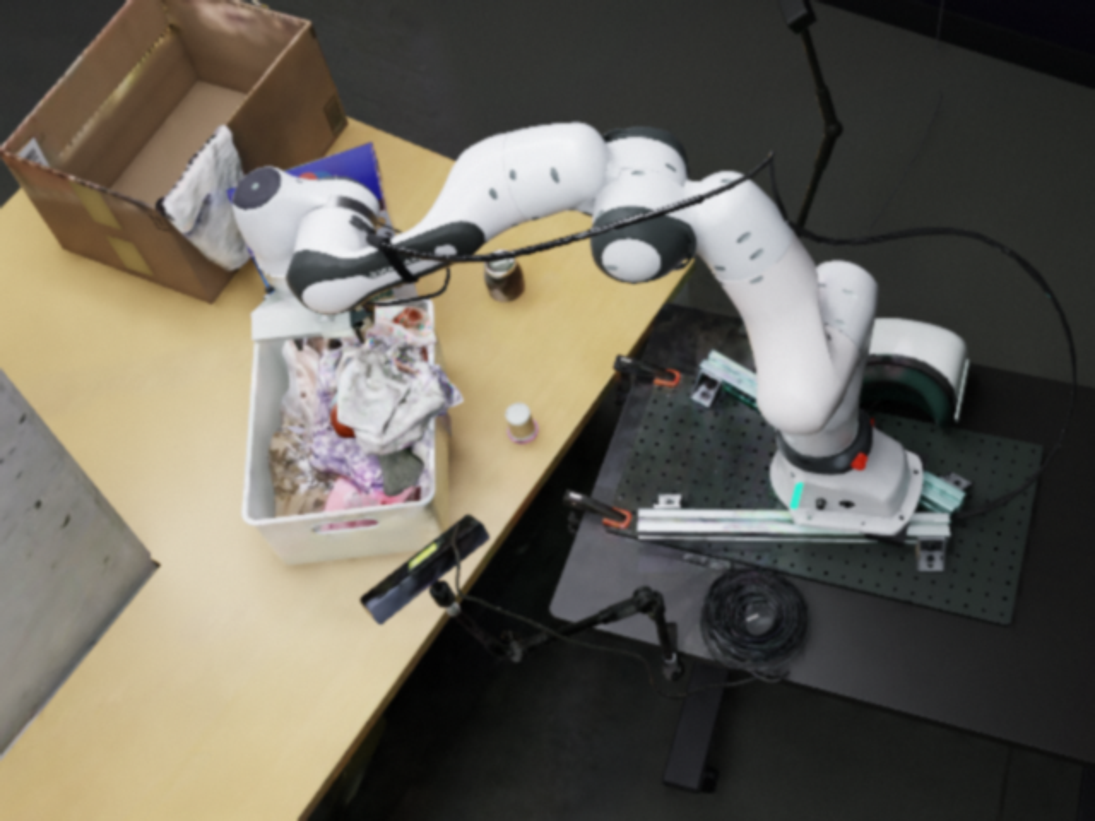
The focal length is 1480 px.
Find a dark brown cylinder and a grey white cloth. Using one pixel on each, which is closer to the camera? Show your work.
Dark brown cylinder: pixel (500, 286), depth ≈ 251.3 cm
Grey white cloth: pixel (397, 418), depth ≈ 221.3 cm
Depths: 221.3 < 251.3
Closer: grey white cloth
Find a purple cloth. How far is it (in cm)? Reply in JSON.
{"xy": [343, 452], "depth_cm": 224.9}
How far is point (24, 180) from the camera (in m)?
2.59
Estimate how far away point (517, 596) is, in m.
3.08
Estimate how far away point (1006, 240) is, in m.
3.38
